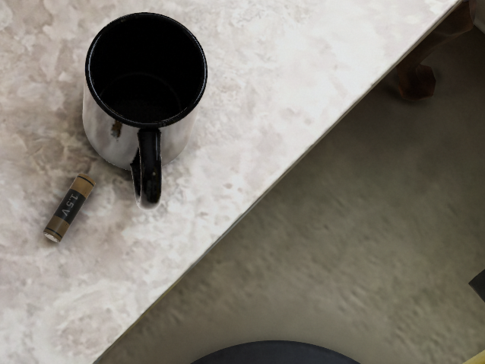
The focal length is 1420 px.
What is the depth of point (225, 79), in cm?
104.4
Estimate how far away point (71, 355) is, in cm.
96.1
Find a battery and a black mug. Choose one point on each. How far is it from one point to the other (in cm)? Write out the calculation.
Battery: pixel (73, 199), depth: about 98.5 cm
Black mug: pixel (143, 65), depth: about 102.8 cm
Gap in the image plane: about 10.4 cm
Depth gap = 102.8 - 98.5 = 4.3 cm
Straight-line distance = sqrt(gap in the image plane^2 + depth gap^2) = sqrt(10.4^2 + 4.3^2) = 11.3 cm
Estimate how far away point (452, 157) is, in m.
1.63
